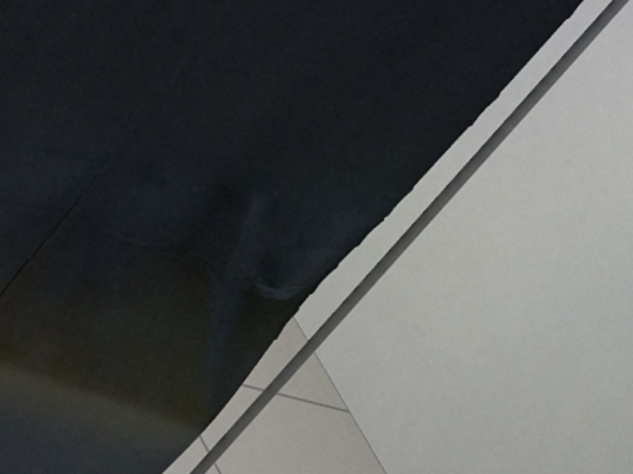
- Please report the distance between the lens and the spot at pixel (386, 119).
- Its depth is about 4.76 metres.
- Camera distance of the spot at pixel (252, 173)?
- The depth is 4.73 metres.
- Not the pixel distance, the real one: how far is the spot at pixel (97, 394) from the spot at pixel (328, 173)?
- Around 0.53 metres, point to point.
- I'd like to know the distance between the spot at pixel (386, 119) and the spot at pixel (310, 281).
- It comes to 0.35 metres.
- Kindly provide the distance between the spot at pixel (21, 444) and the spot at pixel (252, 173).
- About 0.62 metres apart.
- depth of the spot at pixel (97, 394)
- The depth is 4.94 metres.
